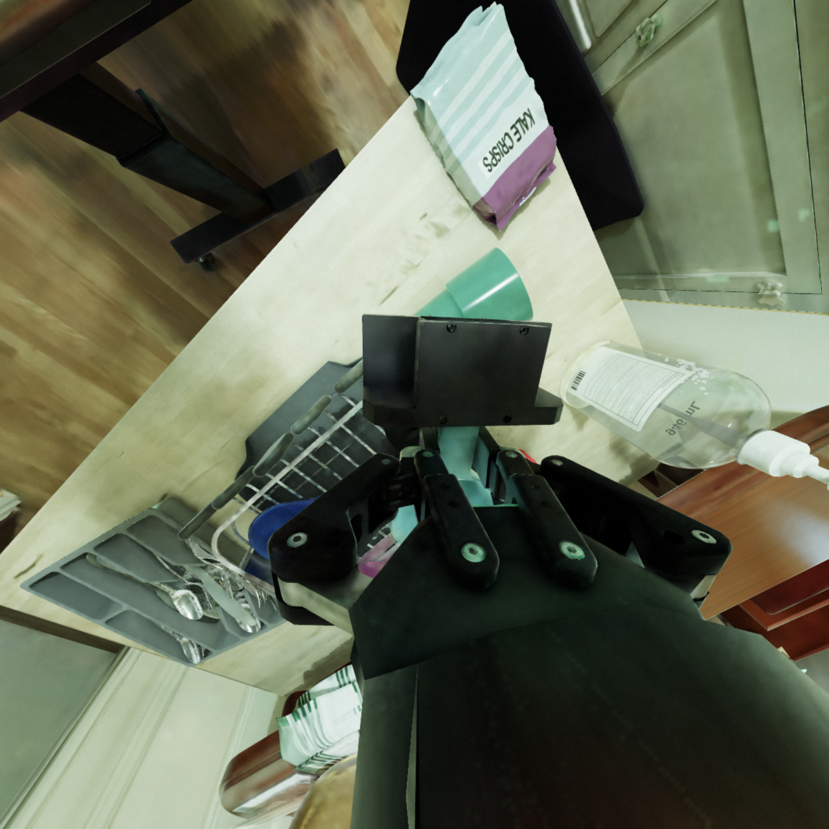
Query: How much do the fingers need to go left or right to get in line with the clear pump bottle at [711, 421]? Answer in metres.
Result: right by 0.231 m
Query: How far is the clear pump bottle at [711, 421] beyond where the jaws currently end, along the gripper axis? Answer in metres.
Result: about 0.054 m
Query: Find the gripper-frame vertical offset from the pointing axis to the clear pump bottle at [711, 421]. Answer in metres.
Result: down by 0.017 m
